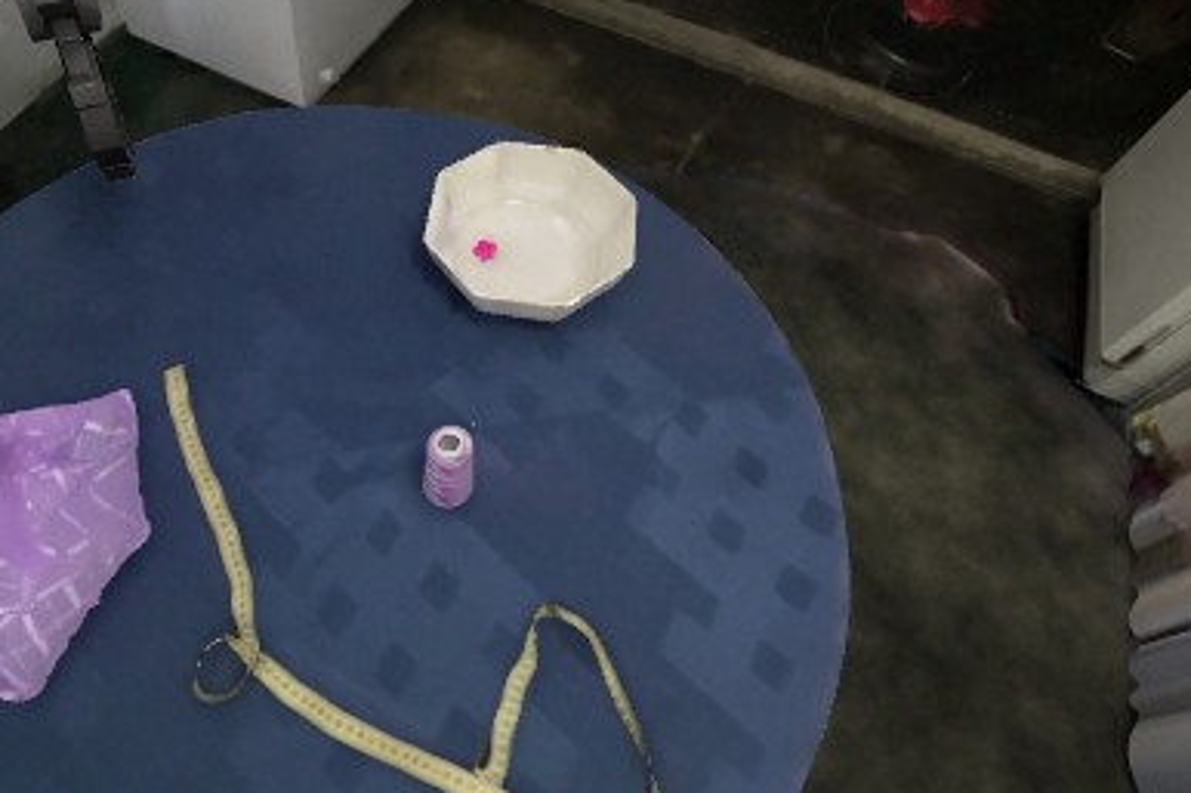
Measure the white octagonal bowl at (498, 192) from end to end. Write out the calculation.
Physical size ≈ 22.8 cm
Edges: (429, 218), (635, 244)
Apparent size = √((635 − 429)² + (244 − 218)²) = 208 px
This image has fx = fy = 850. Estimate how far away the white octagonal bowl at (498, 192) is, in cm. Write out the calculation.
Depth = focal length × physical size ÷ apparent size = 850 × 22.8 ÷ 208 = 93.2 cm
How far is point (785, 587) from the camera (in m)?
0.810
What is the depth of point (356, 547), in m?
0.793
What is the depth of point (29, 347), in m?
0.874
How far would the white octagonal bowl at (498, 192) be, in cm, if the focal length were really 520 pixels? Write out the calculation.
Depth = focal length × physical size ÷ apparent size = 520 × 22.8 ÷ 208 = 57.0 cm
